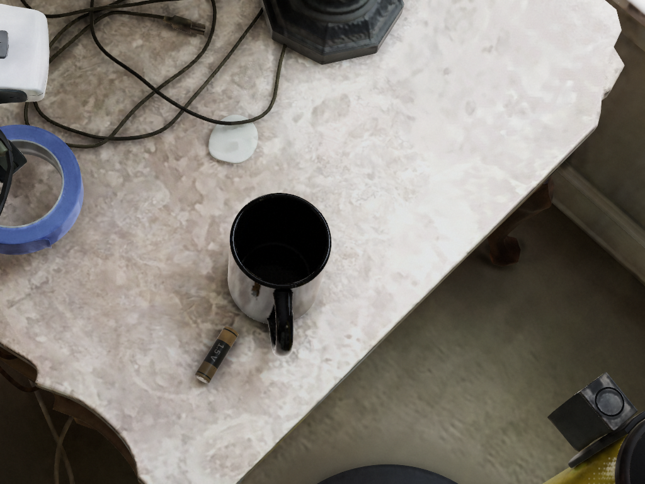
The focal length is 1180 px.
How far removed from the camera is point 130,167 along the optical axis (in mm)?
1053

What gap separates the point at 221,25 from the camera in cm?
111.4

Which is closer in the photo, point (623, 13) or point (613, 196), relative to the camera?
point (623, 13)

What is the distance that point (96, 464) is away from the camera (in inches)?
59.11

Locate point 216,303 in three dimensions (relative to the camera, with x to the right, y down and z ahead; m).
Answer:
(-0.091, 0.053, 1.014)

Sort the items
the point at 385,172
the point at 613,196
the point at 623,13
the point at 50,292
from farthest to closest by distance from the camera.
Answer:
the point at 613,196, the point at 623,13, the point at 385,172, the point at 50,292

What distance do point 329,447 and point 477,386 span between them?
0.219 meters

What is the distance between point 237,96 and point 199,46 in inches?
2.48

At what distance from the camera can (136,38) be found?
1101mm

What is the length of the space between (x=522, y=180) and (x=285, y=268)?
0.781 ft

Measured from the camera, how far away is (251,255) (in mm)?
1026

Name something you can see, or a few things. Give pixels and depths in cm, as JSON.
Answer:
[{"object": "battery", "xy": [220, 347], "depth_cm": 98.5}, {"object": "black mug", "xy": [278, 236], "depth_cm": 102.8}, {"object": "blue tape roll", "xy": [67, 205], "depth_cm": 97.7}, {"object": "black cable", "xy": [181, 24], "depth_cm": 109.9}]

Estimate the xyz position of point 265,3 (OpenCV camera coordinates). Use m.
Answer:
(-0.054, -0.224, 1.108)

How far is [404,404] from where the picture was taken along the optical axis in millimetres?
1567

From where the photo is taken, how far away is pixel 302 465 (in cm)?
152.5

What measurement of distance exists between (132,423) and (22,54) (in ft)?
1.061

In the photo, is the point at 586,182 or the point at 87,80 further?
the point at 586,182

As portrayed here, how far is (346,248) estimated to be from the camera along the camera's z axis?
1044mm
